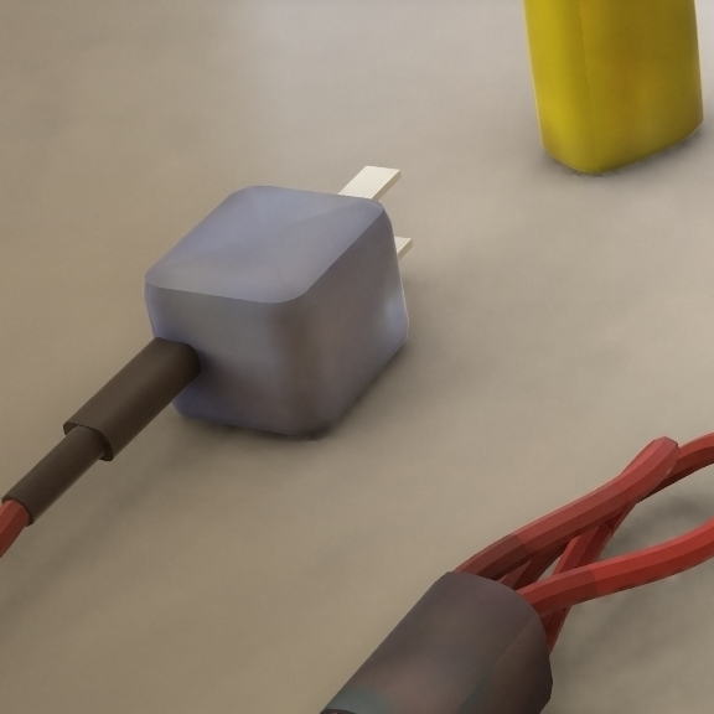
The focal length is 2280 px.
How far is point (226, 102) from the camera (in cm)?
43.6
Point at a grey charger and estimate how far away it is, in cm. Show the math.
Pixel: (303, 322)
Endpoints: (152, 332), (402, 289)
Size in the image = sqrt((402 - 152)**2 + (332 - 289)**2) = 254 px
Physical size ~ 3.9 cm
Distance = focal length * physical size / size in the image = 2280 * 3.9 / 254 = 35.0 cm
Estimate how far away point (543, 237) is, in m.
0.381
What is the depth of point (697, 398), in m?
0.336
